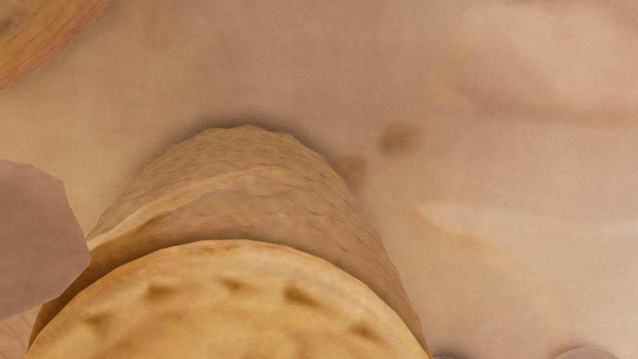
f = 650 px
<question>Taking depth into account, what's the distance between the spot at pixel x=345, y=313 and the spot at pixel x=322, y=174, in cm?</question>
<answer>6.6 centimetres.</answer>
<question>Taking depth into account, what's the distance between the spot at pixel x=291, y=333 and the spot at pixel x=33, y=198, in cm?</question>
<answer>5.5 centimetres.</answer>
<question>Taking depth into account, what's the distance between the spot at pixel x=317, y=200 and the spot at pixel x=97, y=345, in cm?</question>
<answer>5.7 centimetres.</answer>
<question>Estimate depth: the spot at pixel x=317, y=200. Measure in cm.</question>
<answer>13.9 centimetres.</answer>
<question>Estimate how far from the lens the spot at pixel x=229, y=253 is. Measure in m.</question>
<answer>0.099 metres.</answer>
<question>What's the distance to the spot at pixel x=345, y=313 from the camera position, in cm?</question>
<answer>10.1 centimetres.</answer>
